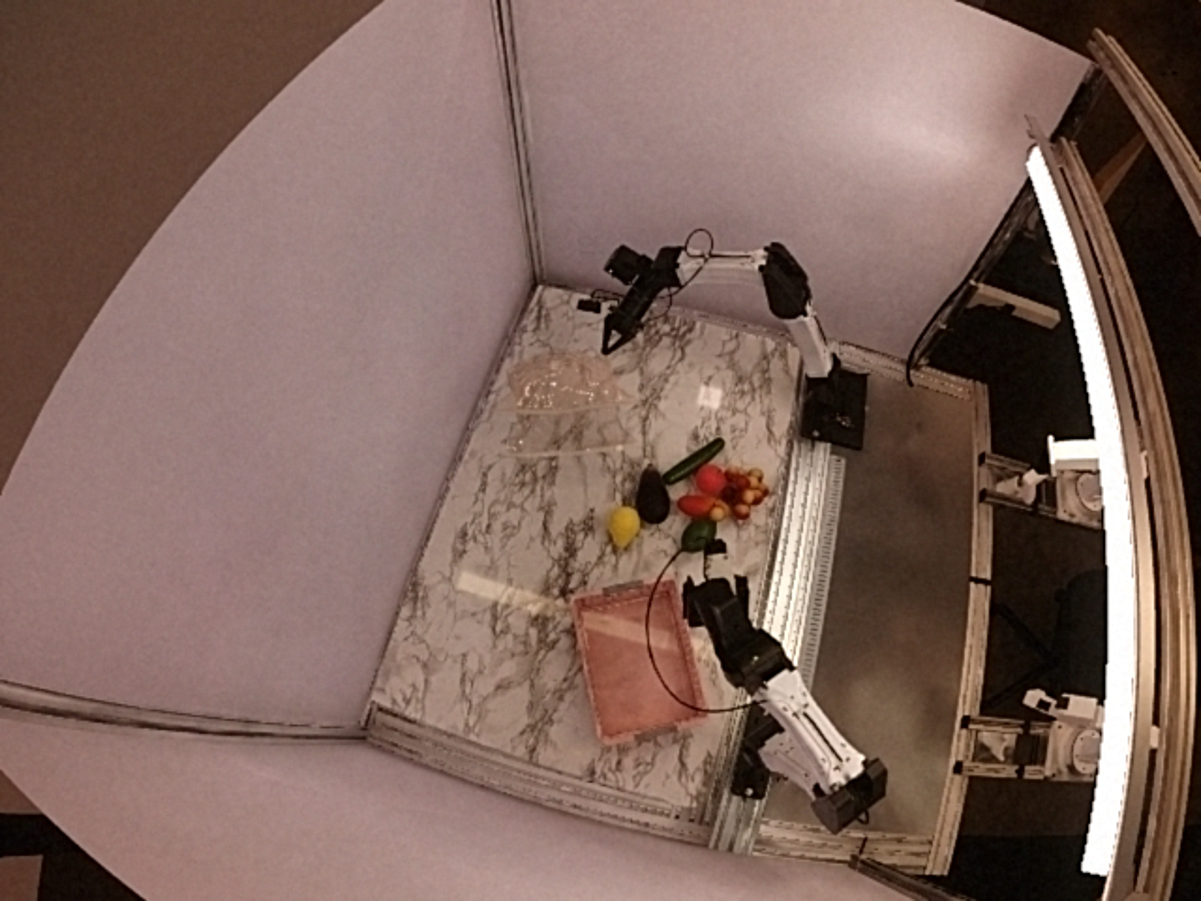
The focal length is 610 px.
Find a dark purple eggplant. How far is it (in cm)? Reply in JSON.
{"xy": [659, 502], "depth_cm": 123.4}
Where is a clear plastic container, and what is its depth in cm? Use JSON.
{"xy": [554, 395], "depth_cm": 112.3}
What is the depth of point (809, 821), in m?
1.009
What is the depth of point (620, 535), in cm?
123.4
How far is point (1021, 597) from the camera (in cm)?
191.5
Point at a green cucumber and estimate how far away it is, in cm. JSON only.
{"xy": [684, 470], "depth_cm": 130.3}
